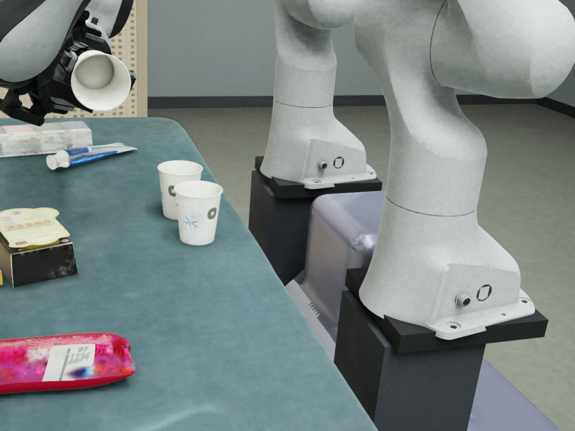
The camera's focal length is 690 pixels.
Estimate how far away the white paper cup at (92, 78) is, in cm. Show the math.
Real span ≈ 7.2 cm
Edges: (72, 72), (129, 91)
Span in the image = √((129 − 72)² + (91 − 72)²) = 60 px
Distance from the camera = focal length × real span ÷ span in the image = 690 × 7.2 ÷ 60 = 82.8 cm
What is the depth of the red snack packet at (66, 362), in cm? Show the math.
Real span ≈ 5.8 cm
Edges: (64, 334), (68, 389)
Span in the image = √((68 − 64)² + (389 − 334)²) = 55 px
Distance from the camera = focal length × real span ÷ span in the image = 690 × 5.8 ÷ 55 = 72.8 cm
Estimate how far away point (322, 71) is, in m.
1.206
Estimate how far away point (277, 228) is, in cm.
128.2
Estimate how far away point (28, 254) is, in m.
0.867
